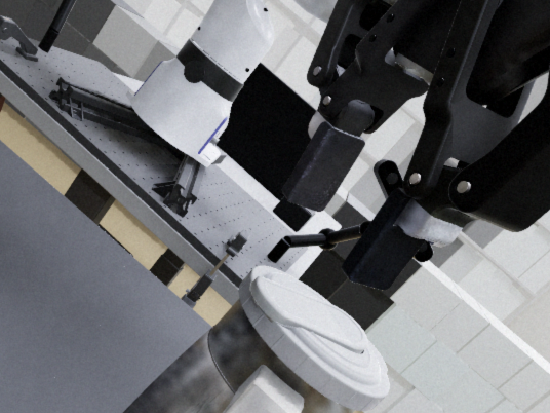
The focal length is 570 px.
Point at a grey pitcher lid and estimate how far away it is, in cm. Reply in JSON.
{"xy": [324, 363], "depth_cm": 24.0}
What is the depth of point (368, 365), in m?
0.264
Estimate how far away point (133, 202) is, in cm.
83.1
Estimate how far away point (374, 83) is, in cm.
22.3
